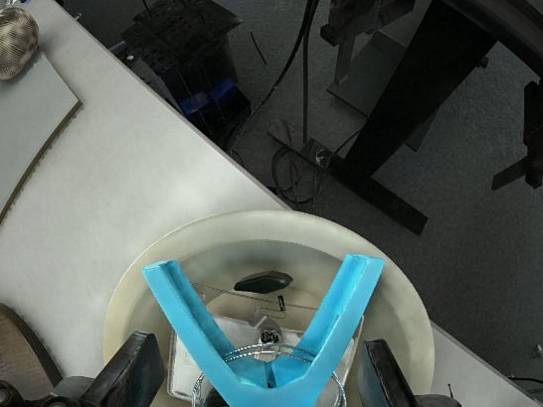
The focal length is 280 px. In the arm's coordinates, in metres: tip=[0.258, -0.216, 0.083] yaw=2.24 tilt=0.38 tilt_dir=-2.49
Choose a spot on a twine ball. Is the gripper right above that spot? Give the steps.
Twine ball: at (2, 51)
Where the gripper would land: (257, 346)
Offset right in the picture ≈ -0.261 m
Offset up in the picture ≈ 0.192 m
Picture right, in the arm's axes = (cos(yaw), sin(yaw)) = (cos(2.24), sin(2.24)) = (-0.620, 0.784)
Picture up, in the arm's axes = (-sin(yaw), cos(yaw)) = (-0.784, -0.620)
Move = offset right · picture right + offset up · picture up = -0.261 · (-0.620, 0.784) + 0.192 · (-0.784, -0.620) = (0.011, -0.324) m
Goal = tip + move = (0.258, -0.216) + (0.011, -0.324) = (0.269, -0.540) m
Distance to move = √(0.011² + (-0.324)²) = 0.324 m
Lined up (within 0.02 m)? 0.324 ≥ 0.02, so no
